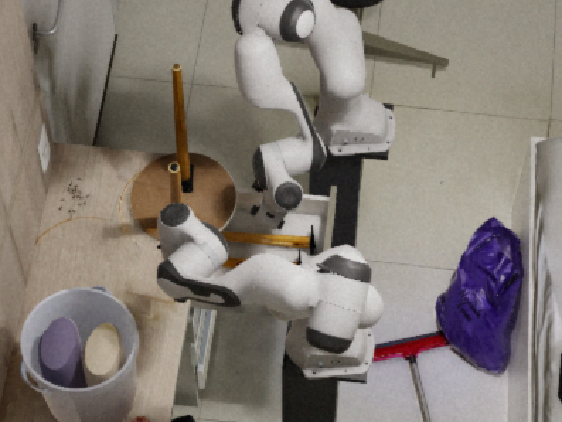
measured distance the floor squeegee at pixel x=408, y=344 to the purple plastic bag at pixel x=487, y=303 (m)	0.3
measured distance the yellow brown wooden leg at pixel x=183, y=153 to the spot at x=333, y=333 (m)	1.0
measured distance the spot at x=150, y=230 to the spot at x=0, y=111 (m)	0.7
measured distance the spot at x=24, y=104 to the spot at x=143, y=206 (m)	0.5
measured distance the spot at x=177, y=271 to the spot at x=183, y=367 (m)	1.0
depth of the purple plastic bag at pixel x=487, y=303 (m)	4.9
depth diff the floor squeegee at pixel x=408, y=344 - the spot at x=333, y=333 (m)	1.5
the yellow brown wooden leg at pixel x=183, y=153 distance from lens (m)	4.3
